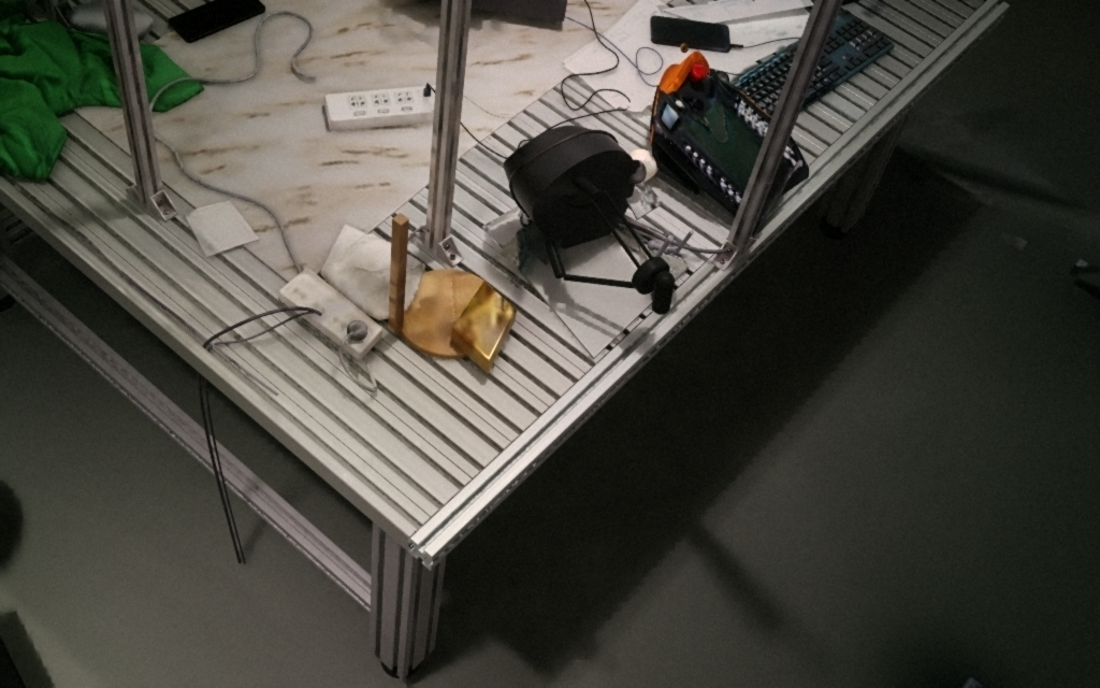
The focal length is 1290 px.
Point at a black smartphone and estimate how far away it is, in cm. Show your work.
Location: (713, 36)
Endpoints: (650, 29), (730, 39)
Apparent span = √((730 - 650)² + (39 - 29)²) = 81 px
True span ≈ 16.2 cm
Distance from the camera = focal length · true span / apparent span = 1290 · 16.2 / 81 = 258.0 cm
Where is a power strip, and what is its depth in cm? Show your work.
Location: (342, 317)
Endpoints: (318, 329), (344, 296)
Apparent span = √((344 - 318)² + (329 - 296)²) = 42 px
True span ≈ 6.8 cm
Distance from the camera = focal length · true span / apparent span = 1290 · 6.8 / 42 = 208.9 cm
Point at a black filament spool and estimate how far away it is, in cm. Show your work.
Location: (559, 259)
Endpoints: (521, 146), (663, 314)
Apparent span = √((663 - 521)² + (314 - 146)²) = 220 px
True span ≈ 34.5 cm
Distance from the camera = focal length · true span / apparent span = 1290 · 34.5 / 220 = 202.3 cm
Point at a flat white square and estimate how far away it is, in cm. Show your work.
Location: (216, 221)
Endpoints: (195, 235), (243, 218)
Apparent span = √((243 - 195)² + (235 - 218)²) = 51 px
True span ≈ 8.3 cm
Distance from the camera = focal length · true span / apparent span = 1290 · 8.3 / 51 = 209.9 cm
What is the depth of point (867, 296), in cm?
322.9
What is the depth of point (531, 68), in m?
2.46
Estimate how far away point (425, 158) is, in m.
2.29
